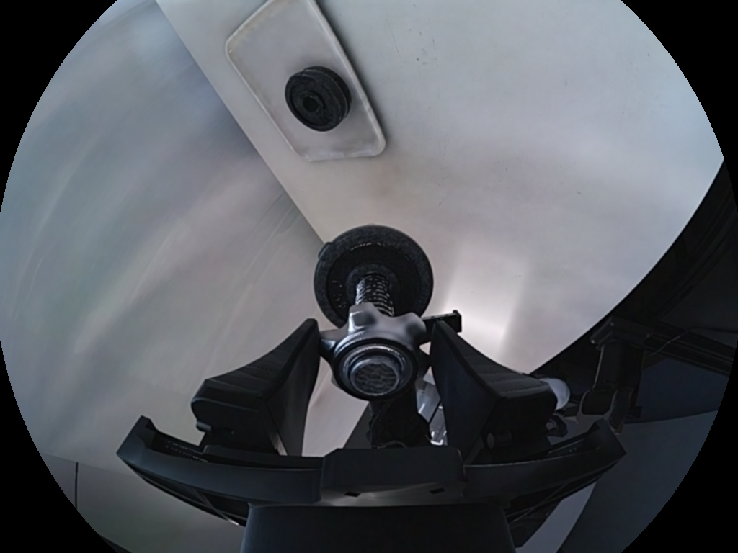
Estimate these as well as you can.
### Which one is deeper in the image, point <507, 201> or the silver star nut located at <393, 335>?
a. the silver star nut located at <393, 335>
b. point <507, 201>
b

### Which one is deeper in the image, point <516, 348> or the silver dumbbell bar located at <375, 372>?
a. point <516, 348>
b. the silver dumbbell bar located at <375, 372>
a

### Which one is deeper in the image, the black plate located at <303, 111> or point <416, 171>?
a. the black plate located at <303, 111>
b. point <416, 171>
b

### Which one is deeper in the image, point <326, 133> or point <463, 313>?
a. point <463, 313>
b. point <326, 133>
a

### Which one is deeper in the image, point <259, 518> or point <411, 190>?
a. point <411, 190>
b. point <259, 518>
a

### How far is the silver star nut located at <393, 335> located from point <516, 348>?
a. 0.80 metres
b. 0.16 metres
c. 0.27 metres
d. 0.47 metres
a

### How far is the silver dumbbell bar located at <375, 372> away from the black plate located at <303, 111>?
a. 0.67 metres
b. 0.34 metres
c. 1.32 metres
d. 0.17 metres
b

